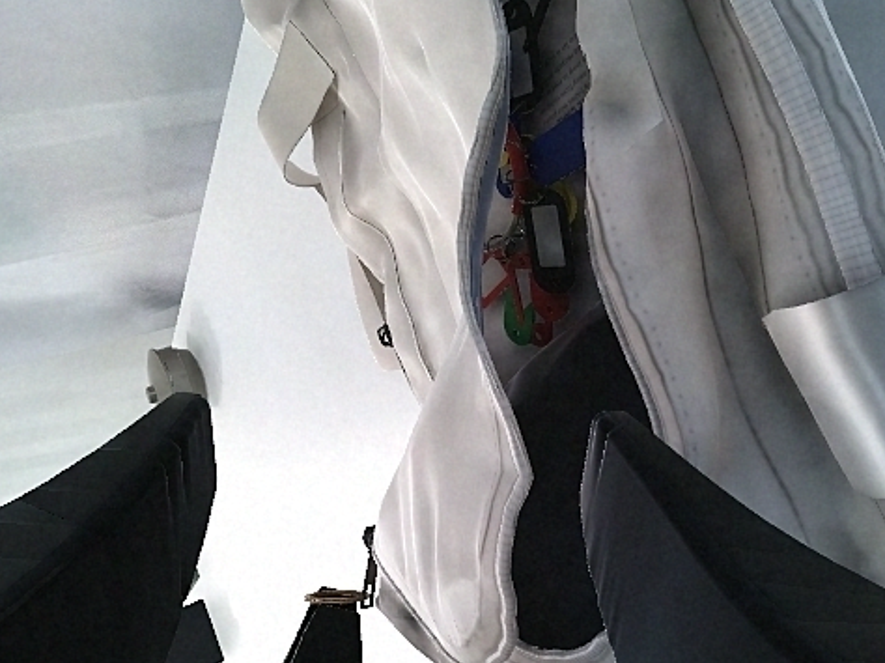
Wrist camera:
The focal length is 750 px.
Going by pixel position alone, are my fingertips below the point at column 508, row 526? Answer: No.
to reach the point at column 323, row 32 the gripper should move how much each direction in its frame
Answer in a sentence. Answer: Go 0.047 meters left, 0.047 meters up and 0.304 meters forward.
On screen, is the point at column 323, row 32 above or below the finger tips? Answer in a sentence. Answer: The point at column 323, row 32 appears above the finger tips in the image.
